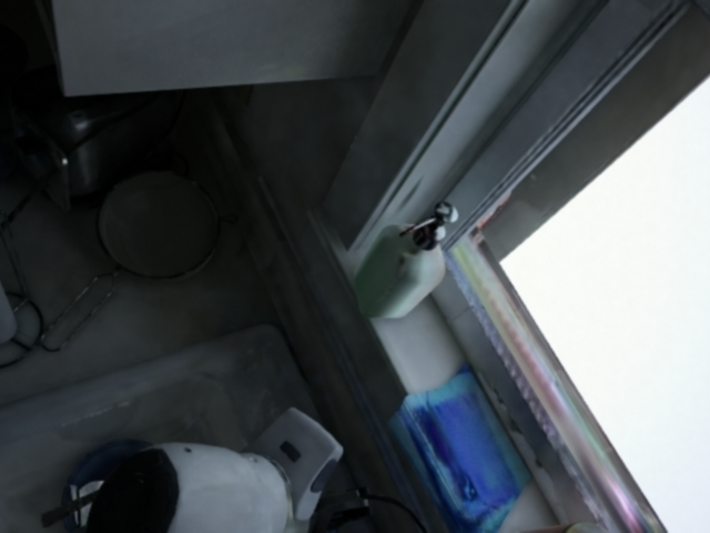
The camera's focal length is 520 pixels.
### Compute the depth difference, pixel (49,476) minus the flat blue rectangle at pixel (453,431). (in metres)
0.184 meters

### Tell me the distance between the camera and the sash at pixel (548,113). (in metres)
0.510 meters

### Where along the depth axis is pixel (182,12), counting from the camera? (in metres)
0.419 meters

